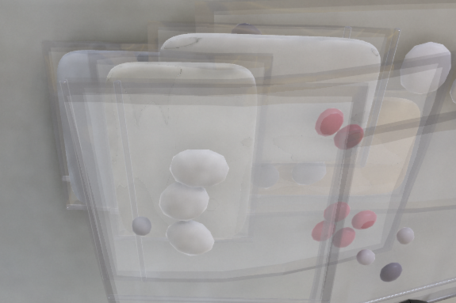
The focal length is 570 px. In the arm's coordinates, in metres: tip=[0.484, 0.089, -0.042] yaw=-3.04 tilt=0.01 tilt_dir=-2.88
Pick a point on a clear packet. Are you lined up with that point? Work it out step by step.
Clear packet: pixel (168, 226)
Where the gripper would land: (226, 296)
Offset right in the picture: about -0.010 m
Offset up in the picture: about 0.019 m
Picture right, in the arm's axes = (cos(yaw), sin(yaw)) = (cos(-3.04), sin(-3.04)) = (-0.995, -0.101)
Picture up, in the arm's axes = (-sin(yaw), cos(yaw)) = (0.101, -0.995)
Move = offset right * picture right + offset up * picture up = -0.010 * (-0.995, -0.101) + 0.019 * (0.101, -0.995) = (0.012, -0.018) m
New position = tip + move = (0.484, 0.089) + (0.012, -0.018) = (0.496, 0.071) m
Length of the move = sqrt(0.012^2 + (-0.018)^2) = 0.022 m
Lined up (within 0.02 m)? 0.022 >= 0.02, so no
